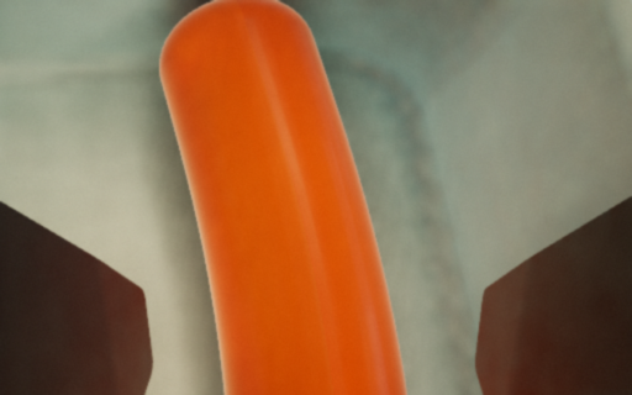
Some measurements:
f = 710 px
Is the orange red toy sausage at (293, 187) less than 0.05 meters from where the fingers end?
yes
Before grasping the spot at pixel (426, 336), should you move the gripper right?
yes
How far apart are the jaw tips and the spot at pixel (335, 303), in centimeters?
1 centimeter
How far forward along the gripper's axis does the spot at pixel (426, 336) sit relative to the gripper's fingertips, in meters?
0.03 meters
